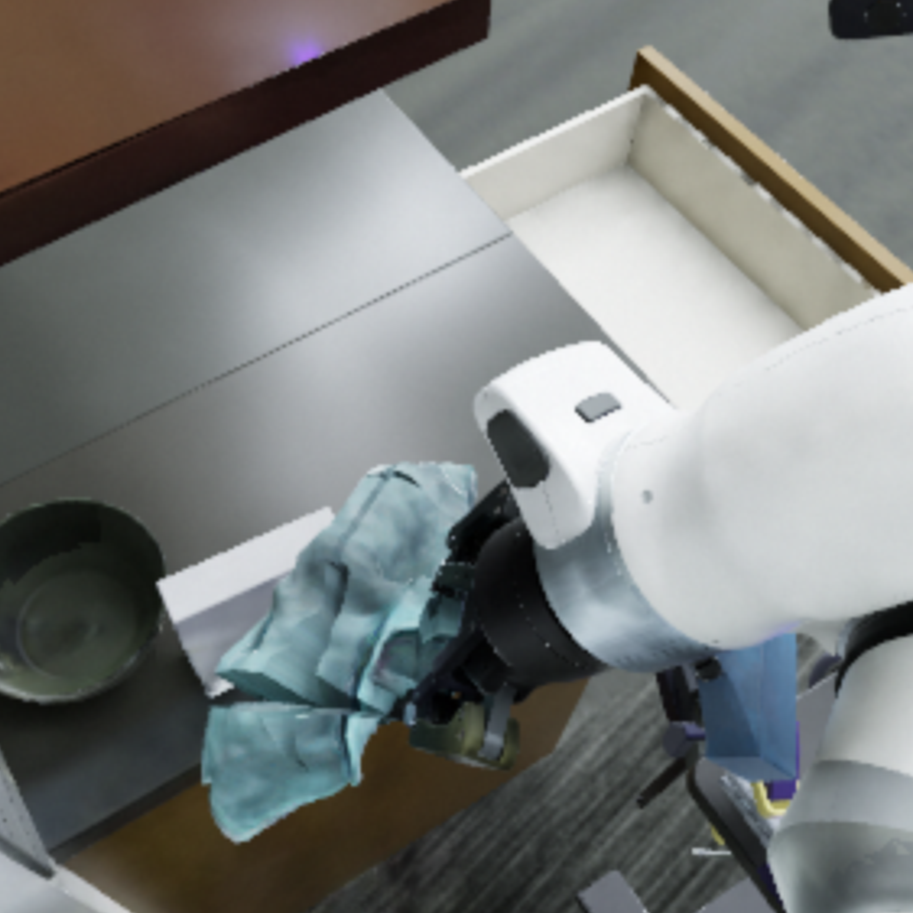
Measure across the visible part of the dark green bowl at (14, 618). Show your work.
Real span ≈ 15.3 cm
Edges: (56, 500), (56, 700)
Span in the image = 700 − 500 = 200 px
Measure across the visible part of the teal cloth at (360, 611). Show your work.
Real span ≈ 26.0 cm
Edges: (219, 828), (458, 464)
Span in the image = √((458 − 219)² + (828 − 464)²) = 435 px
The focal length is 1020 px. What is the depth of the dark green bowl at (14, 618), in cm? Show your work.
Distance = focal length × real span / span in the image = 1020 × 15.3 / 200 = 78.0 cm
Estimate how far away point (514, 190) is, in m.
1.178
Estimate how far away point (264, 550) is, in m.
0.700
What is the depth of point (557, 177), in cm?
120.3
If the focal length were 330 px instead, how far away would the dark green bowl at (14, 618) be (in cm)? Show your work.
Distance = focal length × real span / span in the image = 330 × 15.3 / 200 = 25.2 cm
